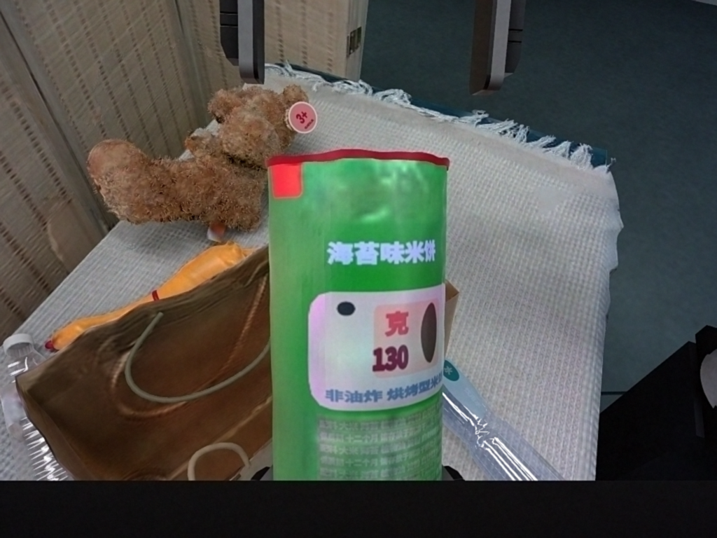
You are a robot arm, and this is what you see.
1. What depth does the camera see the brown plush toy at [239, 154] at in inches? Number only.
26.1
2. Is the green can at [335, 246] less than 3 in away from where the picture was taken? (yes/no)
No
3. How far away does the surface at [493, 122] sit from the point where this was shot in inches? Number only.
37.8
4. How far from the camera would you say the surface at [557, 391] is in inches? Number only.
24.0
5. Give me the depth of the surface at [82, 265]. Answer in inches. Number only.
26.9
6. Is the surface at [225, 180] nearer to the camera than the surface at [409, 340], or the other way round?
surface at [409, 340]
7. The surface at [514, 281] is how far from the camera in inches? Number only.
28.2
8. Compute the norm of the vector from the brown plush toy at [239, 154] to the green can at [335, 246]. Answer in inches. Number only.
22.1
